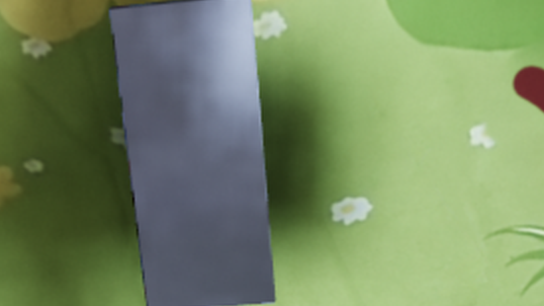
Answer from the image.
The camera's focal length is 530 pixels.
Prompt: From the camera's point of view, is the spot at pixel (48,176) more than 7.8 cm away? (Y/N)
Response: Y

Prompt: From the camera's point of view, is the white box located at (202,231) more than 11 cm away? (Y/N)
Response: Y

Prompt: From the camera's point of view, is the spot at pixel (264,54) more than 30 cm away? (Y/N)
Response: N

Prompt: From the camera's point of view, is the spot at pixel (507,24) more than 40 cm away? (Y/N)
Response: N

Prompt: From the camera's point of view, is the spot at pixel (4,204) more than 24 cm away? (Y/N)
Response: N

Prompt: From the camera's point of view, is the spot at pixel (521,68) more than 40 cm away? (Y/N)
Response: N

